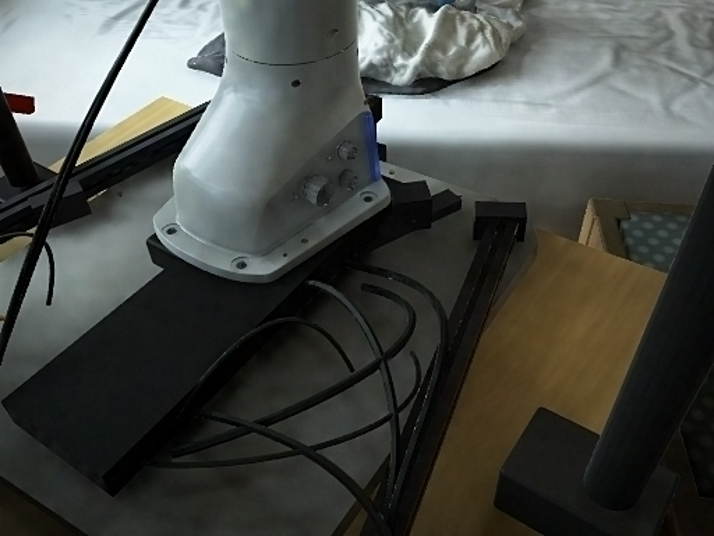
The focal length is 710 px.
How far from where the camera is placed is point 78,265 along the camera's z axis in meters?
0.674

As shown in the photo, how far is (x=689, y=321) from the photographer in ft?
1.052

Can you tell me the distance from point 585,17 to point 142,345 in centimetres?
98.8

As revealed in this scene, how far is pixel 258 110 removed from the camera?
56.5 cm

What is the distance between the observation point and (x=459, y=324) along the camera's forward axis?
569 mm

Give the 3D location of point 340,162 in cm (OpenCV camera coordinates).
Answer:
(-1.4, -9.0, 60.5)

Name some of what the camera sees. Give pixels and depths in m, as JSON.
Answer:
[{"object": "dark gray shirt", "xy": [368, 83], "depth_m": 1.046}]

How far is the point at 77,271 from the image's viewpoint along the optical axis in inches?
26.32

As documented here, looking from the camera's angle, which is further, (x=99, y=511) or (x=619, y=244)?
(x=619, y=244)

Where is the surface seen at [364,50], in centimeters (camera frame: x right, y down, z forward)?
(1.1, -31.6, 103.6)

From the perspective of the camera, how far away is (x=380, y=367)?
1.657ft

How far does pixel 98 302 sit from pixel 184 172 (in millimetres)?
152

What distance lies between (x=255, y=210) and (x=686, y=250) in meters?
0.338

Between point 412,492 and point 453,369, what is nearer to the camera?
point 412,492

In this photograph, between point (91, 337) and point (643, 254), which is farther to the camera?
point (643, 254)

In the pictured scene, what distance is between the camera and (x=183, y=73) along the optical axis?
1118mm

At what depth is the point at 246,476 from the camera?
50.4 centimetres

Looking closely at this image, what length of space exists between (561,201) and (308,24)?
59.2 centimetres
